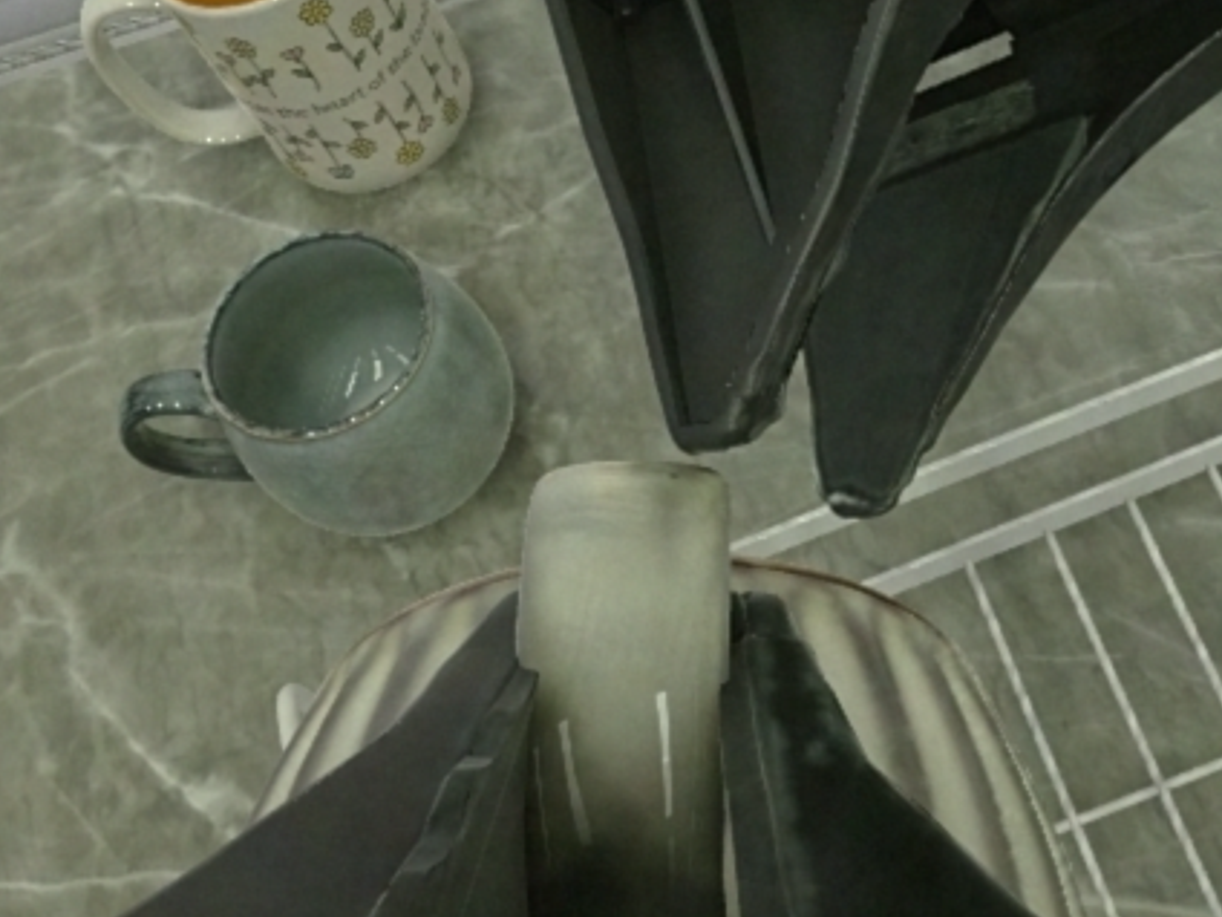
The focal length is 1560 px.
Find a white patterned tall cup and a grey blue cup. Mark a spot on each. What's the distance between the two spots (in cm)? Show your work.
White patterned tall cup: at (327, 53), depth: about 57.5 cm
Grey blue cup: at (376, 384), depth: about 59.8 cm
Offset across the image: about 12.3 cm
Depth offset = 59.8 - 57.5 = 2.3 cm
Total distance = sqrt(offset across the image^2 + depth offset^2) = sqrt(12.3^2 + 2.3^2) = 12.5 cm
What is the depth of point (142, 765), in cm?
55.1
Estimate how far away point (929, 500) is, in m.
0.540
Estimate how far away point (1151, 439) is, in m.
0.535
